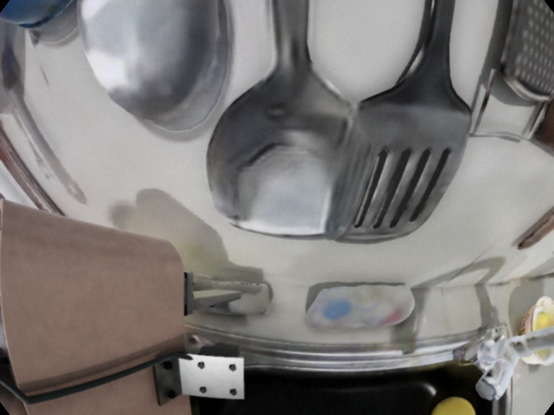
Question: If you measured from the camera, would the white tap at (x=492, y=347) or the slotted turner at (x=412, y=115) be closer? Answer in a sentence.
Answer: The nearer one is the slotted turner.

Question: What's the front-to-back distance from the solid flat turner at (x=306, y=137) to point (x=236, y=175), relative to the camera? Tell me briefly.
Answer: Just about 2.1 centimeters.

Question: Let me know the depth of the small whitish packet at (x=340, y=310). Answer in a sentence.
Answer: It's about 21.8 centimeters away.

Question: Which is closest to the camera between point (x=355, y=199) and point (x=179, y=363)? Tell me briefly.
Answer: Looks like point (x=179, y=363).

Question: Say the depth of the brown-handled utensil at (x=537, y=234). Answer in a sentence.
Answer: It's 13.0 centimeters away.

